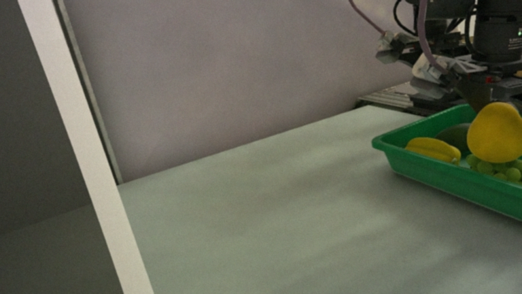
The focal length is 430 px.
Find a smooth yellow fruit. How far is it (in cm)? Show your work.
Pixel: (503, 130)
Edge pixels: (494, 102), (494, 162)
Size in the image = 162 - 102 = 60 px
Physical size ≈ 8.3 cm
Depth = focal length · physical size / size in the image = 430 · 8.3 / 60 = 59.5 cm
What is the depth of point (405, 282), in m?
0.51
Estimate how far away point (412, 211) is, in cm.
65.1
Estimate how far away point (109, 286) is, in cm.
202.7
